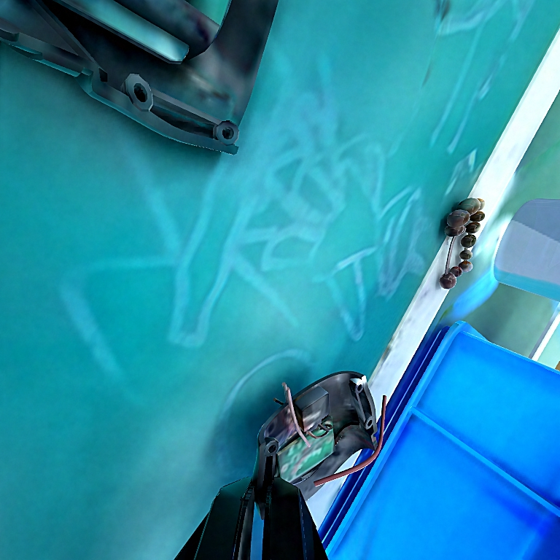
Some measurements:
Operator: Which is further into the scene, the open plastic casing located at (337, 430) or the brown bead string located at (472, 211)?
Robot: The brown bead string.
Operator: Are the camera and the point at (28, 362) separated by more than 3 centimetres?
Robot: Yep.
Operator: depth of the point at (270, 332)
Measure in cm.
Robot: 10.5 centimetres.
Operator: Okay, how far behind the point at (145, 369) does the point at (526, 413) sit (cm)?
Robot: 7.0 centimetres.
